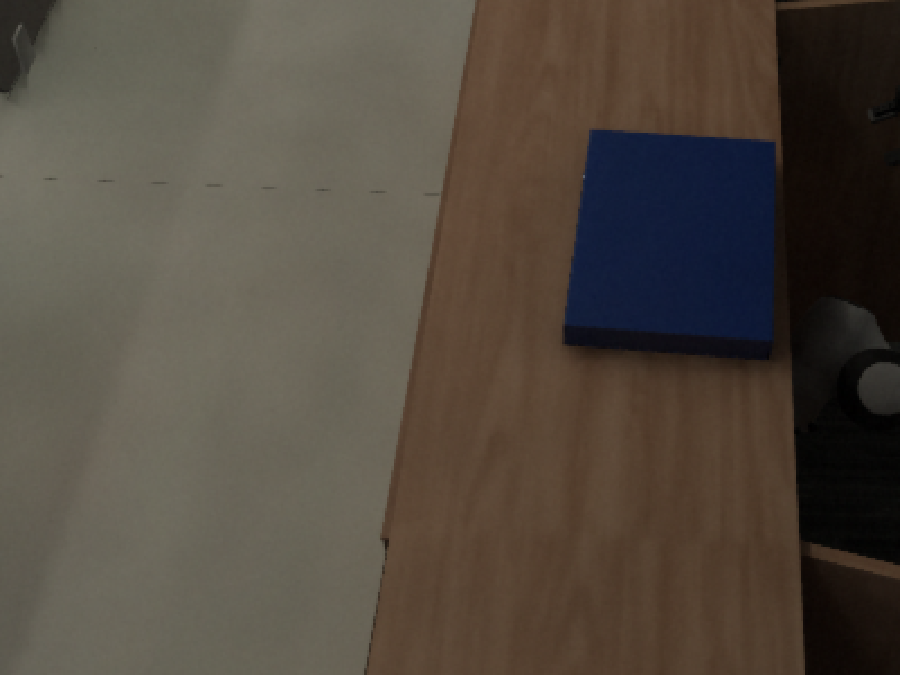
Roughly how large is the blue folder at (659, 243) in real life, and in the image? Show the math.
Real size ≈ 22.9 cm
Endpoints: (576, 238), (773, 251)
Apparent size = √((773 − 576)² + (251 − 238)²) = 197 px
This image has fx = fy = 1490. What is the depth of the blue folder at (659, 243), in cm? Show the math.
Distance = focal length × real size / apparent size = 1490 × 22.9 / 197 = 173.2 cm
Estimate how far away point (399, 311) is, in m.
1.874
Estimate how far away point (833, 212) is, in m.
2.464
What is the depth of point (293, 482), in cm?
169.9
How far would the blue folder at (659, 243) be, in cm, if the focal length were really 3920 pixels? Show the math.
Distance = focal length × real size / apparent size = 3920 × 22.9 / 197 = 455.7 cm
